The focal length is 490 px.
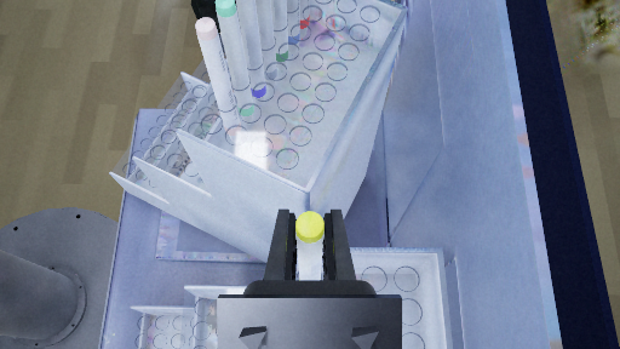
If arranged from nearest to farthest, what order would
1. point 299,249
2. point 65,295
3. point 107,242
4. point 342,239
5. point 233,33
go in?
1. point 342,239
2. point 299,249
3. point 233,33
4. point 65,295
5. point 107,242

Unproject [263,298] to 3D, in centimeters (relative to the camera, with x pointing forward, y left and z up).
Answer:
(7.2, 0.7, -1.8)

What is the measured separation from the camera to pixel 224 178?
0.34m

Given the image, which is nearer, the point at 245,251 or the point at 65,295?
the point at 245,251

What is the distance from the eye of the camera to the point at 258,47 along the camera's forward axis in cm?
30.1

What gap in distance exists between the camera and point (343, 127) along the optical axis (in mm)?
296

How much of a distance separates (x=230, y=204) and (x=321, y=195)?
0.308 feet

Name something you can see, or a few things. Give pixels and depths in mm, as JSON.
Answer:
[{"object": "pink-capped white marker", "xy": [216, 61], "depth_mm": 262}]

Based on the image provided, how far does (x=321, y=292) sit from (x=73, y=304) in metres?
1.27

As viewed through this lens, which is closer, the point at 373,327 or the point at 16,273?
the point at 373,327

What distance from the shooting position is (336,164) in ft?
1.09

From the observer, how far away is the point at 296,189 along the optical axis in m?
0.28

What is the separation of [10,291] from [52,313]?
0.603 feet

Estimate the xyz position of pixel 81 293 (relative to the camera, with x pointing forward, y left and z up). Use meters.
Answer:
(1.212, 0.559, -0.292)

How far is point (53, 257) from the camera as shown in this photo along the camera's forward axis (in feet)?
4.13

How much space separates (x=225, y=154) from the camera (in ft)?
0.95

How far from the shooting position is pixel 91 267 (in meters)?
1.25
